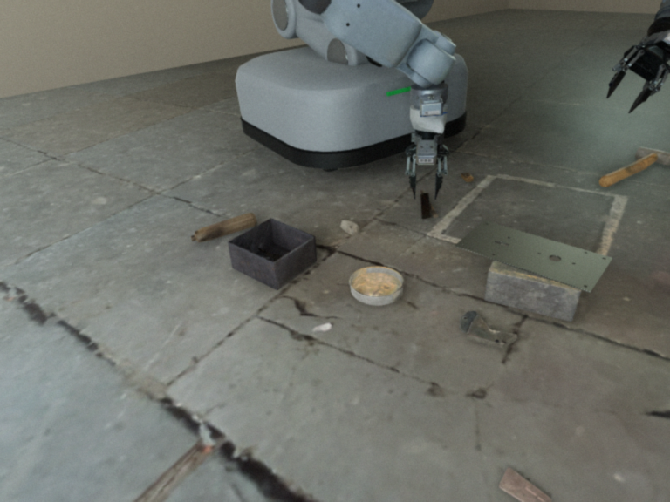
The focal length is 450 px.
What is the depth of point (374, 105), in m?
1.106
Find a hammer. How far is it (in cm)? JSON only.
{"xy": [647, 154], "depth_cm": 115.6}
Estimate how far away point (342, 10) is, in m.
0.754
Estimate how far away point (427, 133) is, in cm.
94.8
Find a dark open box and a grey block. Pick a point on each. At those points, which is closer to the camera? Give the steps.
Dark open box: at (277, 233), depth ~ 93.4 cm
Grey block: at (509, 280), depth ~ 71.4 cm
Comparison: 71.4 < 93.4
Closer: grey block
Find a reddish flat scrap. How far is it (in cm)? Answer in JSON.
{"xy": [512, 481], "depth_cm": 49.6}
